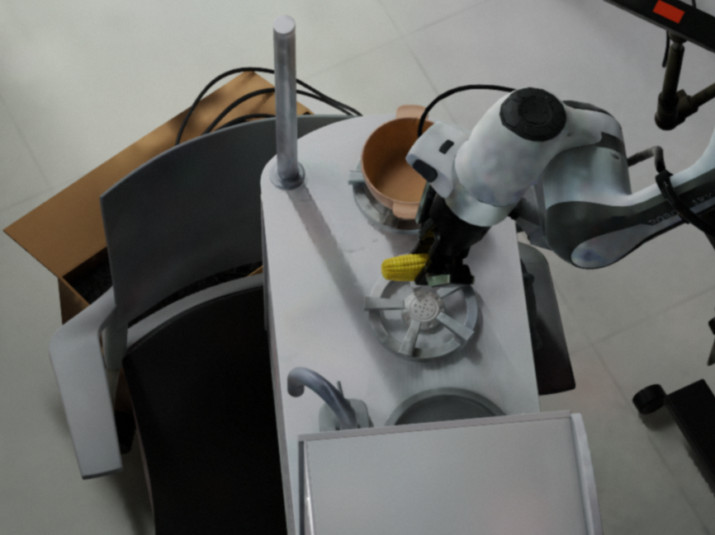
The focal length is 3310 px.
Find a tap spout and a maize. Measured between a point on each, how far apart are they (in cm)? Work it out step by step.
Tap spout: at (313, 382), depth ~ 372.7 cm
Maize: at (410, 268), depth ~ 382.1 cm
Offset across the image ~ 16.7 cm
Depth offset = 382.1 - 372.7 = 9.4 cm
Straight-line distance = sqrt(offset across the image**2 + depth offset**2) = sqrt(16.7**2 + 9.4**2) = 19.2 cm
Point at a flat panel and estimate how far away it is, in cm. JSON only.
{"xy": [584, 457], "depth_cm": 341.4}
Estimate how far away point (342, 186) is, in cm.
402.5
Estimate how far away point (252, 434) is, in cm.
435.7
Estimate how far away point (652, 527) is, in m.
4.79
